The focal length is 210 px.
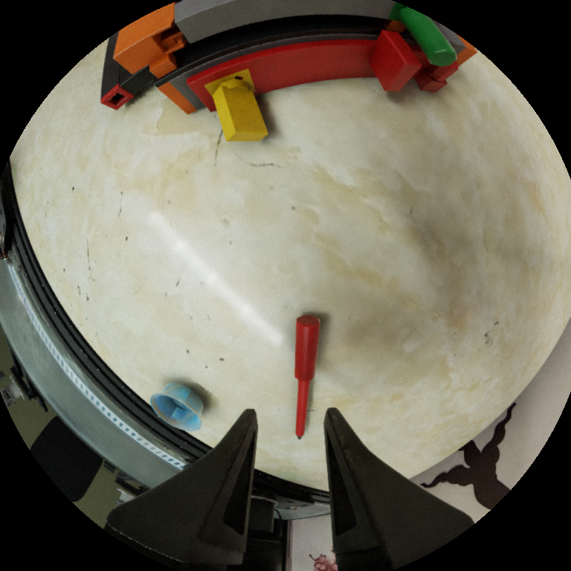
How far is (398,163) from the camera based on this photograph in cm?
9.3

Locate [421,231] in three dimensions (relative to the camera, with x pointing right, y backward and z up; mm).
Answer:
(81, -104, 32)

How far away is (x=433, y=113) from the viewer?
0.257 ft

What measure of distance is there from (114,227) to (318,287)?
0.145m

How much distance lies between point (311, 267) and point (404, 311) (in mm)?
67

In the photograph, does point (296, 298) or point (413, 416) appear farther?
point (413, 416)

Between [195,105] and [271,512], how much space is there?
0.396 metres

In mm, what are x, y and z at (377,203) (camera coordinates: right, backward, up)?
(50, -101, 45)

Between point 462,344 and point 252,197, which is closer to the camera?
point 252,197

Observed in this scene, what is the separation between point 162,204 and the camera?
4.11 inches

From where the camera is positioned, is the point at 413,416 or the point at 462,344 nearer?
the point at 462,344

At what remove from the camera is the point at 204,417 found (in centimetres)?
15.7

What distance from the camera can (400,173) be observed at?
0.310 feet

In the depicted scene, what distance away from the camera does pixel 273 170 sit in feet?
0.323

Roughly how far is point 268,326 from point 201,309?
0.043m

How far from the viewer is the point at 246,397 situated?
0.145 m

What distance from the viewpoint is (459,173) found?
0.294ft
